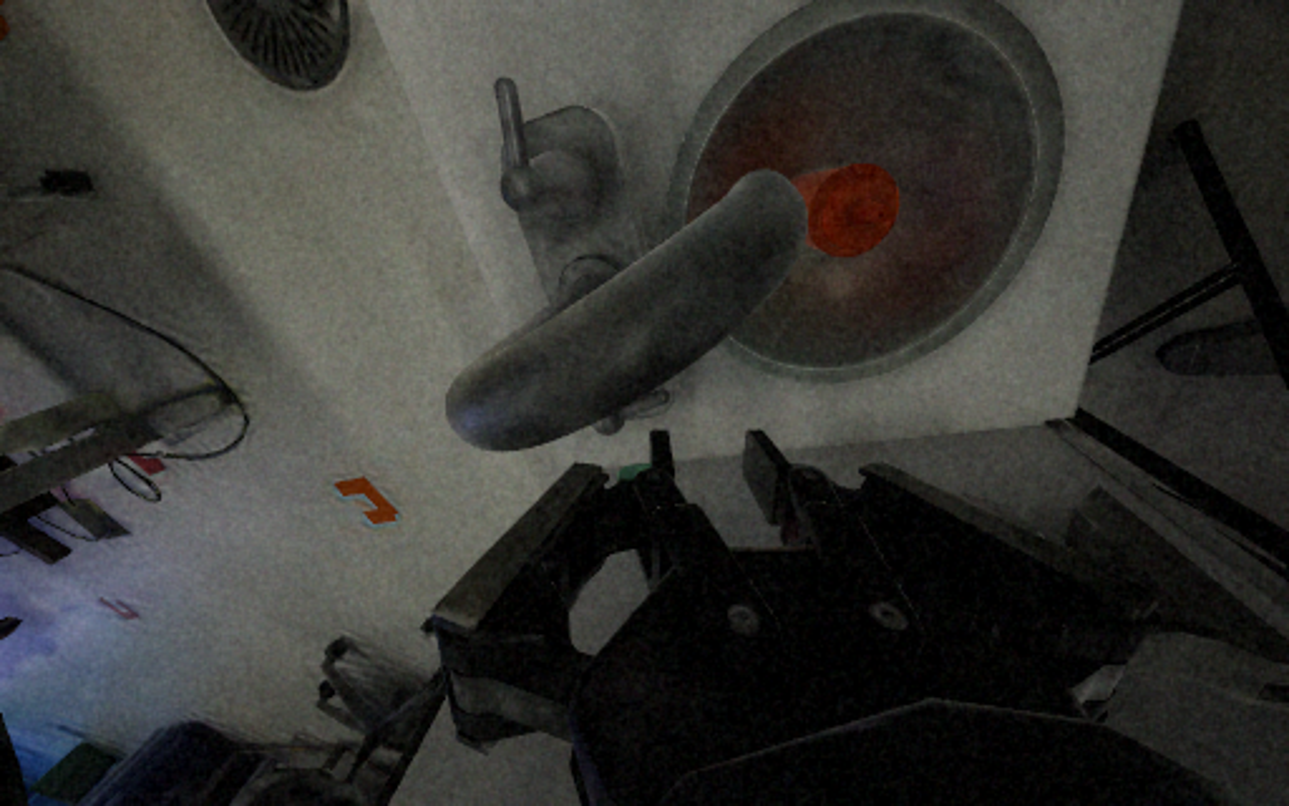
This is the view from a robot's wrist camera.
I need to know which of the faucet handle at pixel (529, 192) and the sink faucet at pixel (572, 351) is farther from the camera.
The faucet handle is the farther one.
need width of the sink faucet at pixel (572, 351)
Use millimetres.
My estimate is 18 mm.
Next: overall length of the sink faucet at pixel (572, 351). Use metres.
around 0.076 m
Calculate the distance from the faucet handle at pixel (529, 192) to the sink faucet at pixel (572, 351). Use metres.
Close to 0.111 m.
